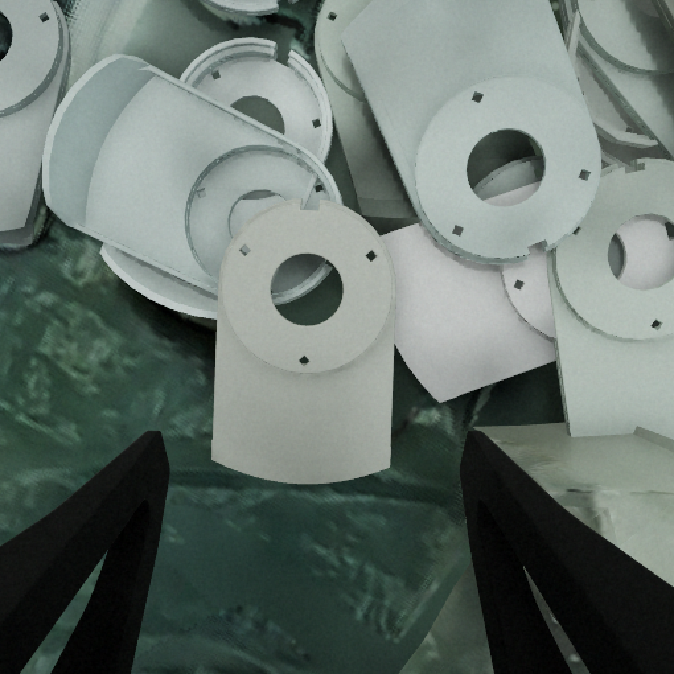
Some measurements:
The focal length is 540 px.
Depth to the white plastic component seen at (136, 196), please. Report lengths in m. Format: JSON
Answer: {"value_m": 0.171}
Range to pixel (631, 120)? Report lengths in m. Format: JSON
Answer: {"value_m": 0.168}
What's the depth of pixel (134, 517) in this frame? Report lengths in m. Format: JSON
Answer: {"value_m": 0.111}
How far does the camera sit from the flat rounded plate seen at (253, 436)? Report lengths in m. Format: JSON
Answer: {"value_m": 0.170}
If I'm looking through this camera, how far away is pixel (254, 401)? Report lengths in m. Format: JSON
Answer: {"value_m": 0.168}
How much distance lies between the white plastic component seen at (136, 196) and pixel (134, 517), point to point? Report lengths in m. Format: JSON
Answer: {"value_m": 0.105}
